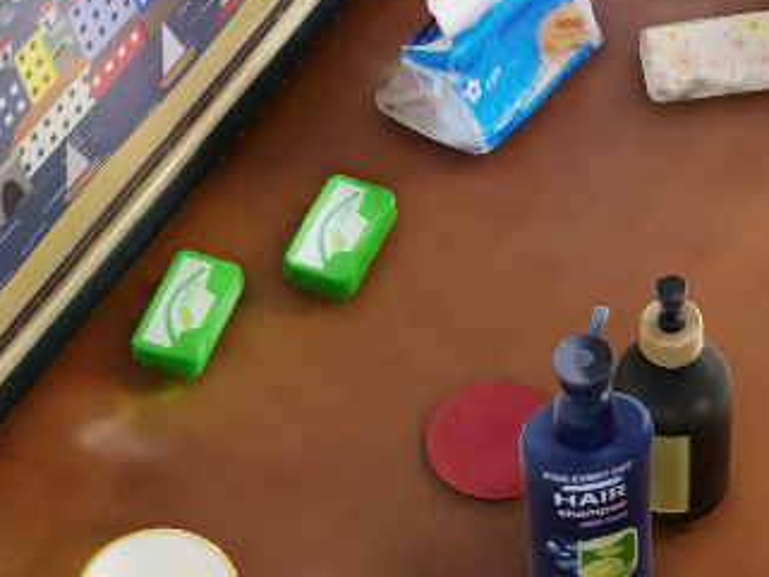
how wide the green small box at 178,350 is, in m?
0.05
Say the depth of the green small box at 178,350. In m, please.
2.24
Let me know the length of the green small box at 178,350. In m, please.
0.09
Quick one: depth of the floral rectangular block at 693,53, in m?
2.36
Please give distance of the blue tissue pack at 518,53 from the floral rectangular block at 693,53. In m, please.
0.12
